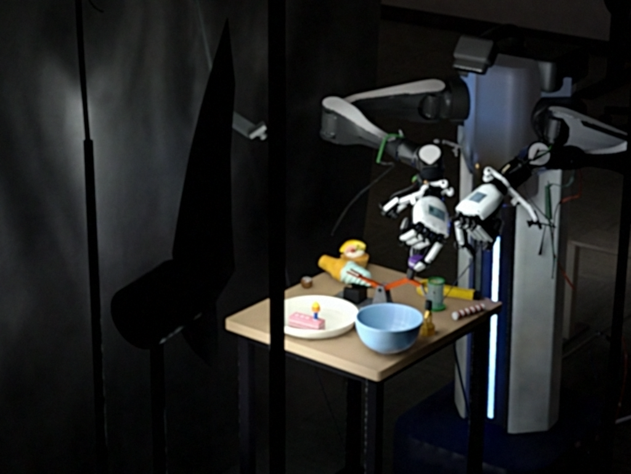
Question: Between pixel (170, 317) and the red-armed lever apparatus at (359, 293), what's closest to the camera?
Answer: pixel (170, 317)

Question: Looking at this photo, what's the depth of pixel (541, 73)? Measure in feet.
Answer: 12.7 feet

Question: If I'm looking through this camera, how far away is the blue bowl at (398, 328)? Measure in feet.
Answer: 11.7 feet

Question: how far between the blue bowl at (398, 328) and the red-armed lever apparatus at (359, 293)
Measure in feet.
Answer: 0.6 feet

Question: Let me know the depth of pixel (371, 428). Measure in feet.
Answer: 11.5 feet

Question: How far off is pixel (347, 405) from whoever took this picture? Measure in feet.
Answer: 13.5 feet

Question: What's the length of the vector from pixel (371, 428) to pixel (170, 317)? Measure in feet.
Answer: 2.4 feet

